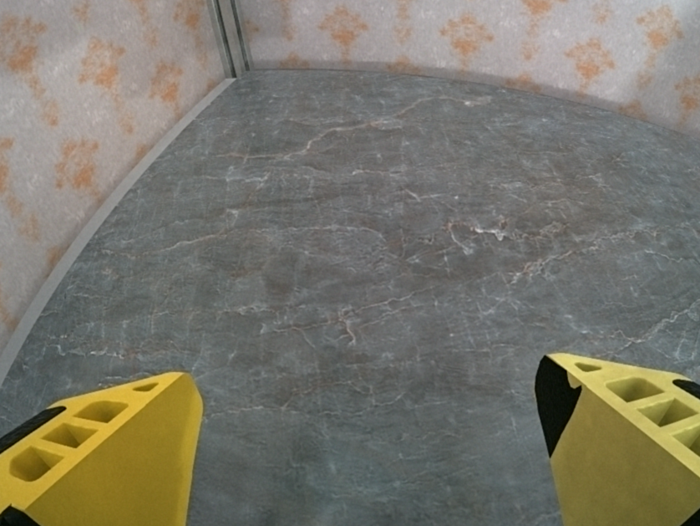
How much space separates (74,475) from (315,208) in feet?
0.725

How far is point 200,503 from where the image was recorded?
146 mm

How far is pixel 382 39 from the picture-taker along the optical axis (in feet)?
1.290

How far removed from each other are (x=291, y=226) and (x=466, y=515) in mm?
193

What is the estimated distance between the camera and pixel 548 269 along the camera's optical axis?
20.8 cm

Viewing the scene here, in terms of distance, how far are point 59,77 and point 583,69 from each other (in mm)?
517

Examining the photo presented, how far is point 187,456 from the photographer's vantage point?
8.7 centimetres

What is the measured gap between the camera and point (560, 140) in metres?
0.287

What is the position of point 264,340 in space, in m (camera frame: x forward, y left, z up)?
(0.197, 0.045, -0.041)

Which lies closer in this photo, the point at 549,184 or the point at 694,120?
the point at 549,184

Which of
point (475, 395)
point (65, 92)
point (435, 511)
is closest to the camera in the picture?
point (435, 511)

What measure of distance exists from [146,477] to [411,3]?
44.5cm

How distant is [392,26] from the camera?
37.7 centimetres

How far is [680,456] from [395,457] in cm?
13.3

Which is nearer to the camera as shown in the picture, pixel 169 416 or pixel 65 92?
pixel 169 416

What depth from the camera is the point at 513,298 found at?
19.9cm

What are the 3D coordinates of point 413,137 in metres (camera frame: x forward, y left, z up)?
(0.298, -0.051, 0.102)

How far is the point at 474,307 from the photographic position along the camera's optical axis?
0.650 feet

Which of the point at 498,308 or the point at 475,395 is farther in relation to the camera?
the point at 498,308

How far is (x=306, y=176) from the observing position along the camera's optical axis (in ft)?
0.910

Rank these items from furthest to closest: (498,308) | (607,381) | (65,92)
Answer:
(65,92) > (498,308) > (607,381)

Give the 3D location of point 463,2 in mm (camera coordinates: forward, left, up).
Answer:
(329, -116, 275)

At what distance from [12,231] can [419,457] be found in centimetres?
32.9
